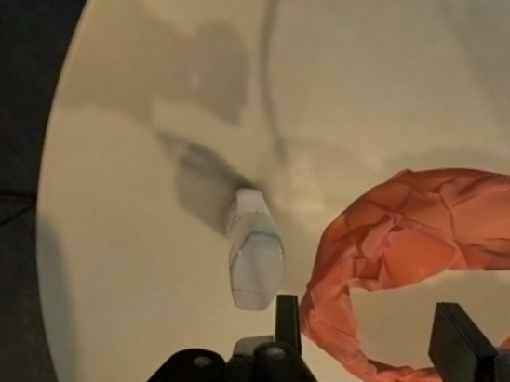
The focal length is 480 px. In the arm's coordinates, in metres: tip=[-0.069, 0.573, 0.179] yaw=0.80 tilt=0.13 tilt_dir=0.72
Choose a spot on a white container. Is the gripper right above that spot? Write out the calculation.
White container: pixel (251, 197)
Spot straight below the gripper: (283, 192)
Gap right in the image ≈ -0.027 m
Gap up in the image ≈ 0.003 m
Image right, in the arm's axes = (cos(yaw), sin(yaw)) = (cos(0.80), sin(0.80)) = (0.697, 0.717)
Image up, in the arm's axes = (-sin(yaw), cos(yaw)) = (-0.717, 0.697)
Move = gap right × image right + gap up × image up = -0.027 × (0.697, 0.717) + 0.003 × (-0.717, 0.697) = (-0.021, -0.017) m
Target = tip + move = (-0.069, 0.573) + (-0.021, -0.017) = (-0.090, 0.556) m
Distance to move = √((-0.021)² + (-0.017)²) = 0.027 m
Lined up (within 0.02 m)? 0.027 ≥ 0.02, so no
